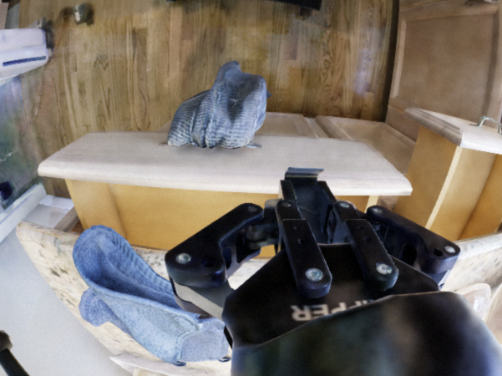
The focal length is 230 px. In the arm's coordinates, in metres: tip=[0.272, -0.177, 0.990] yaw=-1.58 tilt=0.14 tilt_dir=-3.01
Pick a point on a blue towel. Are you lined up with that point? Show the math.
Blue towel: pixel (230, 113)
Going straight down, the gripper lands at: (267, 80)
Error right in the image ~ -0.067 m
Error up in the image ~ 0.028 m (measured parallel to the ground, though from here the point appears below the landing spot)
Image right, in the arm's axes = (cos(yaw), sin(yaw)) = (cos(-1.58), sin(-1.58)) = (-0.009, -1.000)
Image up, in the arm's axes = (-sin(yaw), cos(yaw)) = (1.000, -0.009)
Move = error right * image right + error up * image up = -0.067 * (-0.009, -1.000) + 0.028 * (1.000, -0.009) = (0.029, 0.067) m
Target = tip + move = (0.272, -0.177) + (0.029, 0.067) = (0.301, -0.110) m
Distance to move = sqrt(0.029**2 + 0.067**2) = 0.073 m
Lined up (within 0.02 m)? 0.073 >= 0.02, so no
